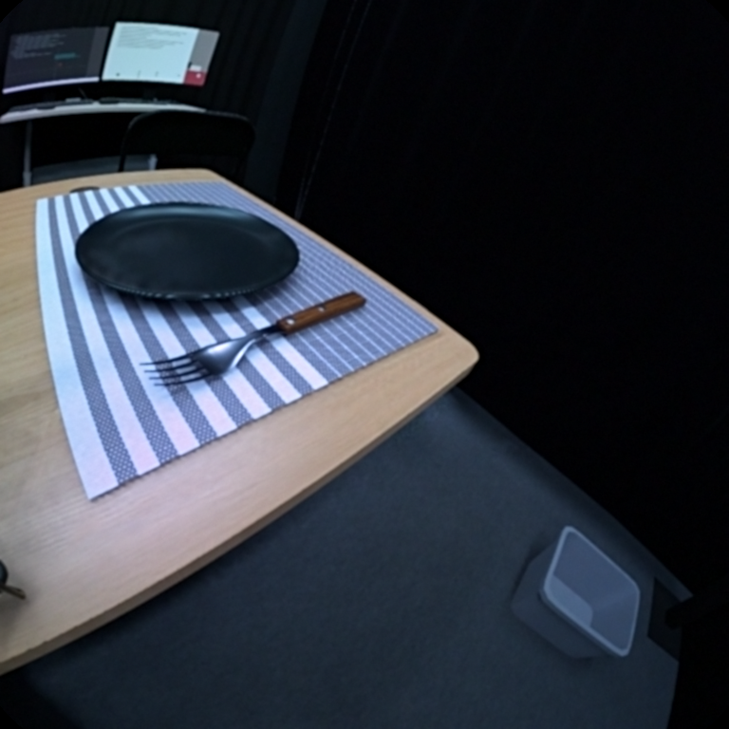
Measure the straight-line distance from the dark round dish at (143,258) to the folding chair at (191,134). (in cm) I'd say 88.8 cm.
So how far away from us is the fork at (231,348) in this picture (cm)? Approximately 20.2 cm.
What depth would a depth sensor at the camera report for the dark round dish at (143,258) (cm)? Somewhere near 23.8 cm.
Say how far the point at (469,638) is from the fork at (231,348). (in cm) Roughly 88.9 cm in a straight line.
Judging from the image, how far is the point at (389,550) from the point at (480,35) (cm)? Estimated: 148.0 cm.
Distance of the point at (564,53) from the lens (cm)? Around 55.7 cm.
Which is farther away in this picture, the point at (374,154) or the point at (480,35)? Looks like the point at (374,154).
